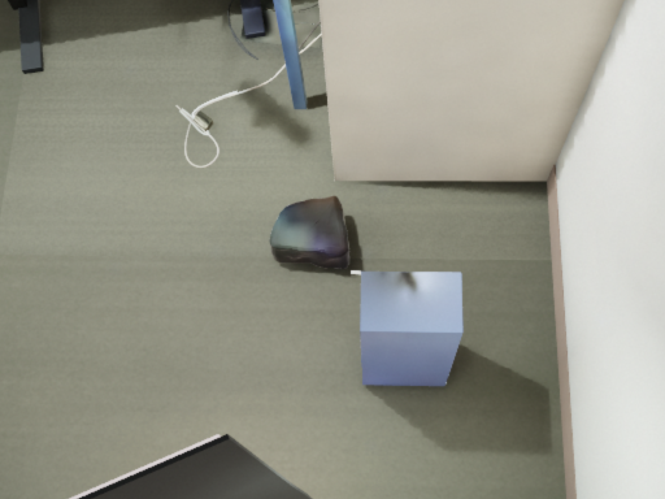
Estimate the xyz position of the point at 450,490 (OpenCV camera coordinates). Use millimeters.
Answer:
(332, 681, 2584)

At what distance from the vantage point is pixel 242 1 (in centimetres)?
317.2

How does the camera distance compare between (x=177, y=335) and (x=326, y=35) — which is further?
(x=177, y=335)

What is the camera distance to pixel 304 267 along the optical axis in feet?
9.33

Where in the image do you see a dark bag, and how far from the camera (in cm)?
(322,239), 271.6 cm

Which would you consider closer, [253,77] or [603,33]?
[603,33]

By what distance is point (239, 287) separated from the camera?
9.280ft

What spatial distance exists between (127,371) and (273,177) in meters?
0.76

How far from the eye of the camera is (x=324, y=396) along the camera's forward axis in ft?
8.84

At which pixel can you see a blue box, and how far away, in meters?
[405,307], 2.185 meters

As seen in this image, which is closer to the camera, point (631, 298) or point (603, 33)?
point (631, 298)

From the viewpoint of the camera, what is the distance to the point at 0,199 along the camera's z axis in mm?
2971

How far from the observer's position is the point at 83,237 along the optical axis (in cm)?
291.1

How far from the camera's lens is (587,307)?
2354 mm

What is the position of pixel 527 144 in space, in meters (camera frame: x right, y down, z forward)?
(0.573, -0.307, 2.689)

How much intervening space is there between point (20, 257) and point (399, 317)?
1.36 metres

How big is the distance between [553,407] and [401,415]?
17.37 inches

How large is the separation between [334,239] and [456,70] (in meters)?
0.65

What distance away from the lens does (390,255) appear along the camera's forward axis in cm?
284.7
